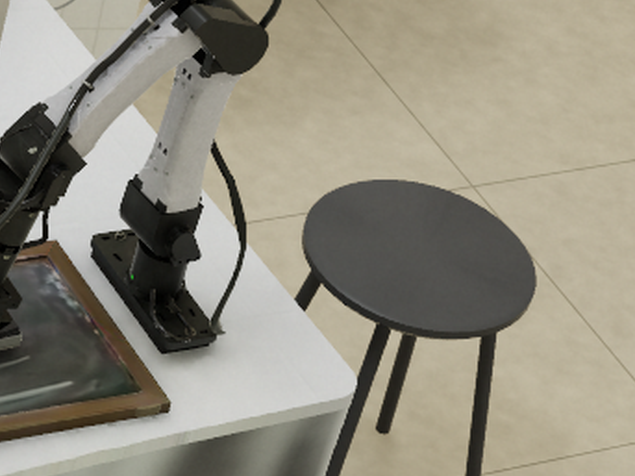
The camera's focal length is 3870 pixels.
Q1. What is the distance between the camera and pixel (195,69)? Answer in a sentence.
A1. The depth of pixel (195,69) is 4.24 m.

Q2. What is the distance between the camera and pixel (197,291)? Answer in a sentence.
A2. The depth of pixel (197,291) is 4.50 m.

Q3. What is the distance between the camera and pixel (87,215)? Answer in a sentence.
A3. The depth of pixel (87,215) is 4.57 m.

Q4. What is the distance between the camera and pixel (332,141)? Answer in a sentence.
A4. The depth of pixel (332,141) is 6.11 m.

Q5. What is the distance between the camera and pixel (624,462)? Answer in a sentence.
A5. The depth of pixel (624,462) is 5.65 m.

